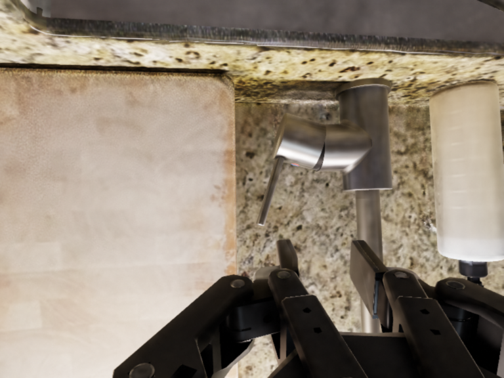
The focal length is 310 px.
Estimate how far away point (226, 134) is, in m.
0.263
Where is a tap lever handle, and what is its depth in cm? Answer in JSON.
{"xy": [300, 146], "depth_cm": 28.2}
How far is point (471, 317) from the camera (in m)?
0.109
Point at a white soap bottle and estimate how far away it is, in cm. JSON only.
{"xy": [464, 121], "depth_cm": 30.1}
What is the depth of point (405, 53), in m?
0.240
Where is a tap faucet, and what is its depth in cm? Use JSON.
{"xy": [370, 162], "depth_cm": 28.8}
